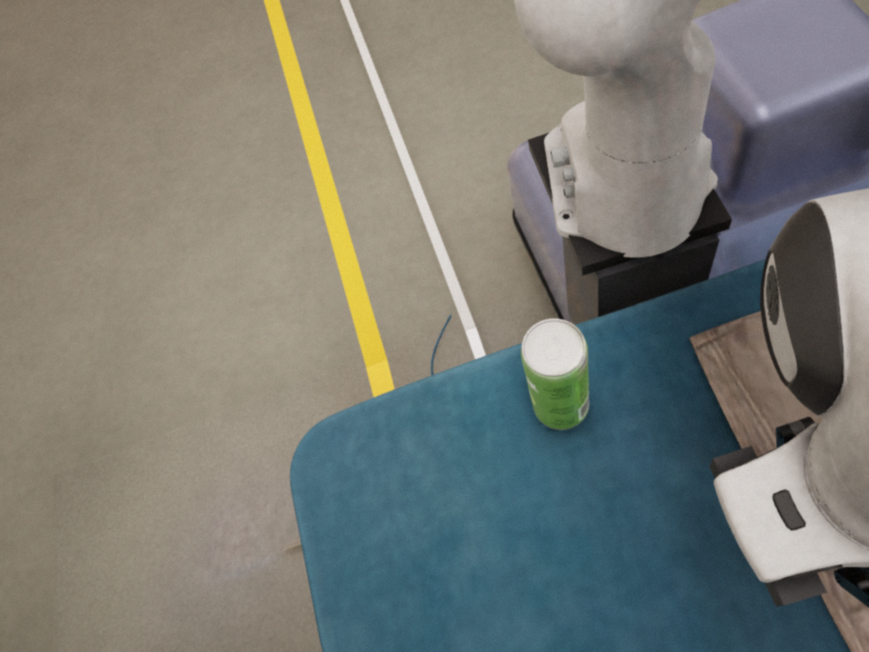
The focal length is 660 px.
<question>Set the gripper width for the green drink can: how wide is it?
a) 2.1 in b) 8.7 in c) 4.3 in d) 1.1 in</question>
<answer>a</answer>
